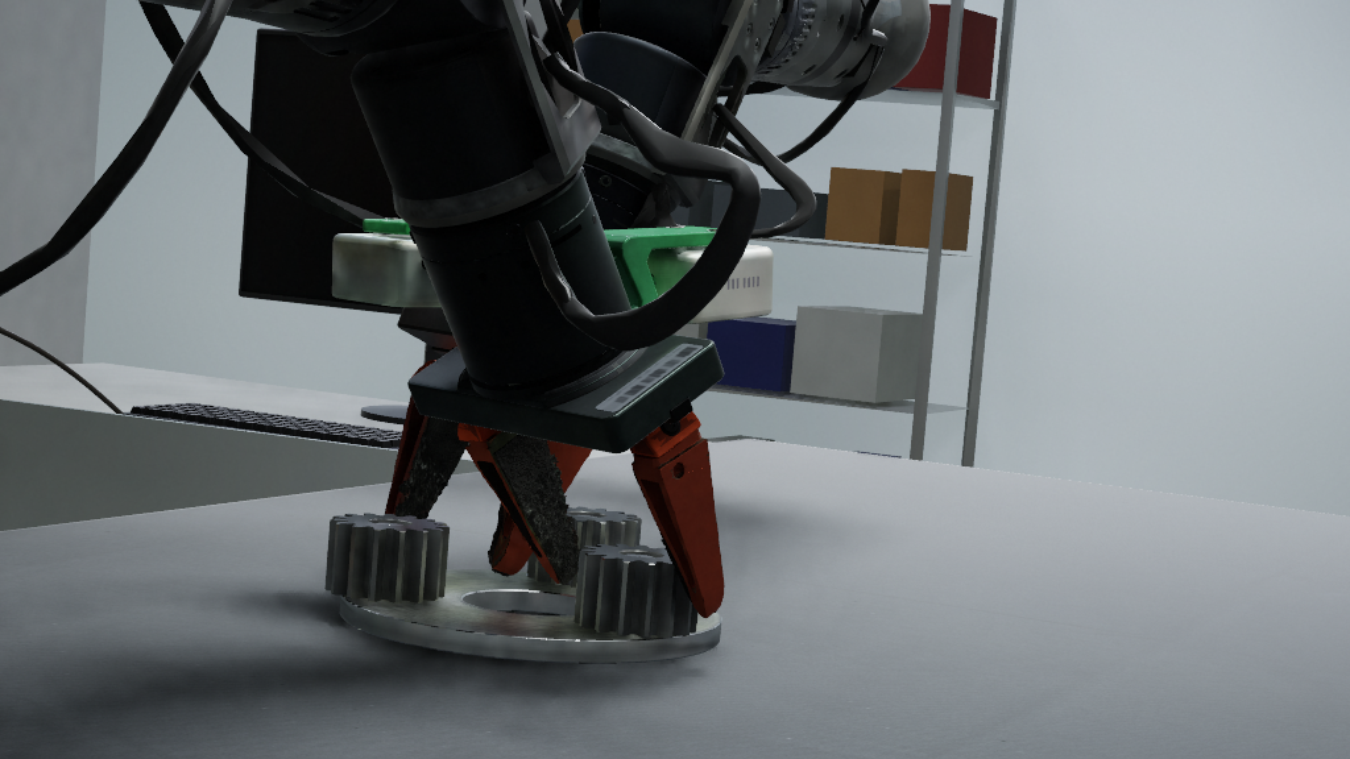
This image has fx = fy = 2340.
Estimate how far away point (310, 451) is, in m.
2.05
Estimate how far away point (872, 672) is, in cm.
80.7
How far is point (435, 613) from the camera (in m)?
0.81
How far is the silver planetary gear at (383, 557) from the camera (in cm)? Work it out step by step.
Actual span ≈ 4.2 cm
Edge pixels: (327, 554), (446, 562)
Span in the image = √((446 − 327)² + (562 − 554)²) = 119 px
Depth = focal length × actual span / span in the image = 2340 × 4.2 / 119 = 82.6 cm
